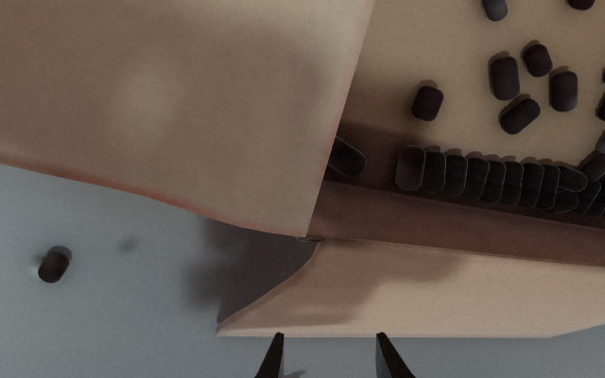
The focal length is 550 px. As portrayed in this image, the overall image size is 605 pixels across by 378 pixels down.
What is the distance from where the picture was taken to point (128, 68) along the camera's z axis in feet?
0.654

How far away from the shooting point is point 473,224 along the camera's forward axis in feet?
1.082

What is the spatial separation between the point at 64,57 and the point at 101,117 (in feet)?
0.080

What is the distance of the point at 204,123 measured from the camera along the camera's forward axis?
20.8 centimetres

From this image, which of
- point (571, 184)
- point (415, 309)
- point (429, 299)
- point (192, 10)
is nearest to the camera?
point (192, 10)

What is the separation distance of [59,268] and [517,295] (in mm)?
264

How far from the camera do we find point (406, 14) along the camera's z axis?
0.315m

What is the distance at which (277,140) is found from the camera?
214 mm

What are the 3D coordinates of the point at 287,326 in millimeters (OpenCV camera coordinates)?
(-9, 88, 350)

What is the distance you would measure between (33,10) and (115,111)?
4.3 cm

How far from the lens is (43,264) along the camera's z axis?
31.0cm

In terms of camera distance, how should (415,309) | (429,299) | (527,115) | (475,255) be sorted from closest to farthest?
(475,255) → (429,299) → (415,309) → (527,115)

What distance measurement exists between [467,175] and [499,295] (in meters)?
0.083

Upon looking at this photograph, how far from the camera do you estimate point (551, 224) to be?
0.395m

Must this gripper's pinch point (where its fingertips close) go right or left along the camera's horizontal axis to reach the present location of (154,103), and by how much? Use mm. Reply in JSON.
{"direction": "left", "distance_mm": 65}

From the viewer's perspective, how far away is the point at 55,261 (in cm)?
30.8

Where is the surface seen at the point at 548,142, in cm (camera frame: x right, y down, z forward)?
(17.4, -3.3, 38.6)

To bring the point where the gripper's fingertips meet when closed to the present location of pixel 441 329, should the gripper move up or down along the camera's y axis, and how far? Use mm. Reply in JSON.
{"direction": "down", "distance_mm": 47}

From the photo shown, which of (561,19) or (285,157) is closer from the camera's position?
(285,157)

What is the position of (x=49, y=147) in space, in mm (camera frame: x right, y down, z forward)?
(-96, -16, 207)

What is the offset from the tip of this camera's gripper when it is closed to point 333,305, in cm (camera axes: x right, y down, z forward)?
(0.7, 0.8, 10.9)

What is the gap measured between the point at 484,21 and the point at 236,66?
7.82 inches

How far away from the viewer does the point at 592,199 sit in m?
0.398

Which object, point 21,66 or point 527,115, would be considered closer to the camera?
point 21,66

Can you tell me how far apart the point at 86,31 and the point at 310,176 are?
0.326 feet

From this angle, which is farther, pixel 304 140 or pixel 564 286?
pixel 564 286

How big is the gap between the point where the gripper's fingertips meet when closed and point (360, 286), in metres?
0.081
